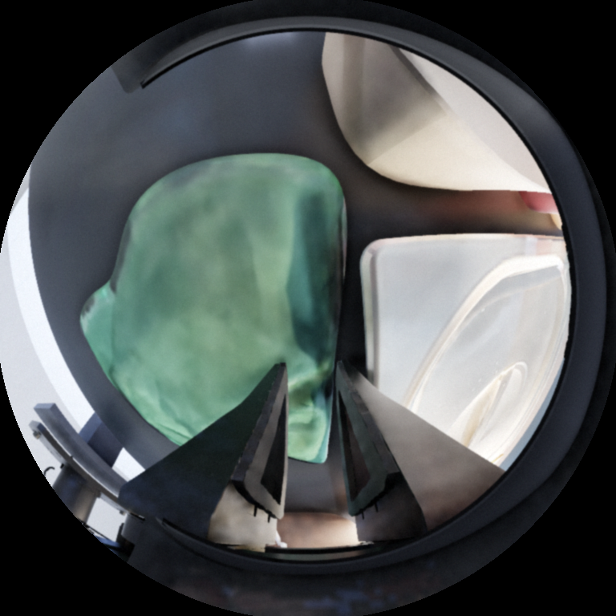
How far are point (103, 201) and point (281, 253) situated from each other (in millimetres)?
100

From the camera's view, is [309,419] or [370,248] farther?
[309,419]

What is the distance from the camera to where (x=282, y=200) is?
7.4cm

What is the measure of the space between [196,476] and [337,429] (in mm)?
115

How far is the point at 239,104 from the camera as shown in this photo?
6.1 cm

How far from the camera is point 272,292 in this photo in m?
0.084

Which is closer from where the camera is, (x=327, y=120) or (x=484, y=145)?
(x=484, y=145)

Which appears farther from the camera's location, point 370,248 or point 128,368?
point 128,368

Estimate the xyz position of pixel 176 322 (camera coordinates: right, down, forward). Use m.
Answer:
(-0.059, 0.007, 0.085)

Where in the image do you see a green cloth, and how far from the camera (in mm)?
(204, 319), 86 mm

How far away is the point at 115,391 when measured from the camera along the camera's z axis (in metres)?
0.099

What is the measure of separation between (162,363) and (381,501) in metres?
0.109

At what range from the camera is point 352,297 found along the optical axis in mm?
96

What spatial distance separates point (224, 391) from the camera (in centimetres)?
9.7

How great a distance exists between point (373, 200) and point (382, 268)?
0.036 m

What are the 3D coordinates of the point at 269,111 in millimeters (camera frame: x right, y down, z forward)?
(-16, -84, 64)

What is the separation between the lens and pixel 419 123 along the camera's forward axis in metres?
0.033

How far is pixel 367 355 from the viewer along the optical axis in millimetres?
81
